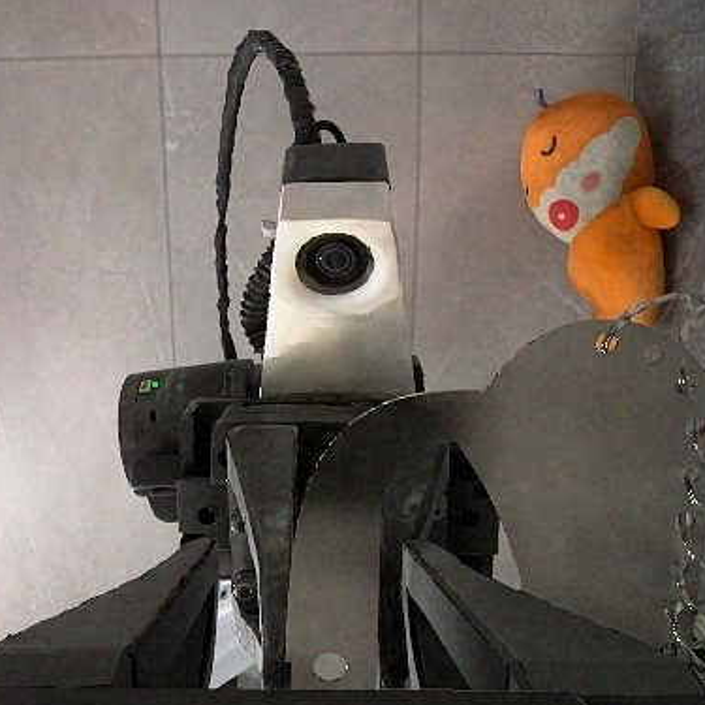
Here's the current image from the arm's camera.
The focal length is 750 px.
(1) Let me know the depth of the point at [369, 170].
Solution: 21 centimeters.
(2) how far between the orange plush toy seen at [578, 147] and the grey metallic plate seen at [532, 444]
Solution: 51 centimeters.
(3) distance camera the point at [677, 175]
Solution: 59 centimeters.
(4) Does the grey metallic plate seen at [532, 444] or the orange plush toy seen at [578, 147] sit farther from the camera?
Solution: The orange plush toy.
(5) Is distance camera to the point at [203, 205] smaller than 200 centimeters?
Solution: Yep.
